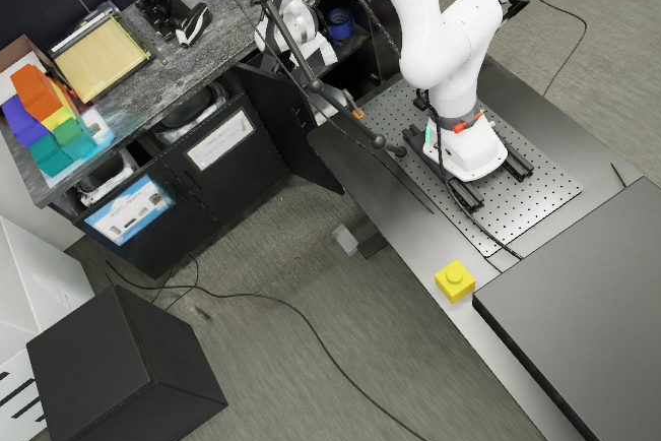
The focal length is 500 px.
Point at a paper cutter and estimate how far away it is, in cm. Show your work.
Location: (95, 65)
Edges: (68, 80), (138, 30)
Size in pixels = √((138 - 68)² + (80 - 30)²) = 86 px
Physical size ≈ 31.7 cm
Depth = focal length · physical size / size in pixels = 500 · 31.7 / 86 = 184.3 cm
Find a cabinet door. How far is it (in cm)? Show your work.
Location: (151, 212)
Edges: (112, 251), (188, 190)
Size in pixels = √((188 - 112)² + (251 - 190)²) = 97 px
Physical size ≈ 39.0 cm
Depth = focal length · physical size / size in pixels = 500 · 39.0 / 97 = 201.0 cm
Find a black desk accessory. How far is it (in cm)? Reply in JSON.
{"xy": [157, 13], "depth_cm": 188.5}
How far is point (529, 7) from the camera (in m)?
2.59
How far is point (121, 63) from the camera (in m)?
1.79
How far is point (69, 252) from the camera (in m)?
2.66
